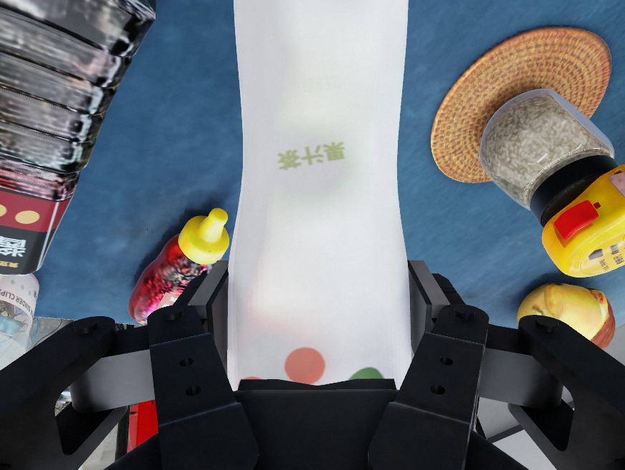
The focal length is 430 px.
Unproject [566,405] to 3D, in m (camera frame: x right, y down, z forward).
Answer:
(0.062, 0.042, 0.104)

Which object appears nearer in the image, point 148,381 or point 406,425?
point 406,425

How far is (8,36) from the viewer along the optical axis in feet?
0.598

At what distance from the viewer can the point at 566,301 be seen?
594 millimetres

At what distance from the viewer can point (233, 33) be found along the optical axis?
0.264 metres

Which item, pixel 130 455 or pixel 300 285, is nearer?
pixel 130 455

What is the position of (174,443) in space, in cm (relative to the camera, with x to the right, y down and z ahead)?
(-1.9, 2.8, 6.0)

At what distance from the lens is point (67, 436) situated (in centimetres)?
9.9

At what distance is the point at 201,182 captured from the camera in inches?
13.98

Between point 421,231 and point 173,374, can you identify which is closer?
point 173,374

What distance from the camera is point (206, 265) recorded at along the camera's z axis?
0.375 meters

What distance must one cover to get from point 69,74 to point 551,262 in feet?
2.020

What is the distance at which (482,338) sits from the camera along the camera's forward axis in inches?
3.81

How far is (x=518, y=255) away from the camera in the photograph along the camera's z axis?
1.842ft

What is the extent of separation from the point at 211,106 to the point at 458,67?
0.183 metres

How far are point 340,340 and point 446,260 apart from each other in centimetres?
44.9

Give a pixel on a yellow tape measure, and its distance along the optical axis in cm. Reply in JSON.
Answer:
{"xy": [612, 230], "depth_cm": 26.2}

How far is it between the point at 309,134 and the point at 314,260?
0.038 metres
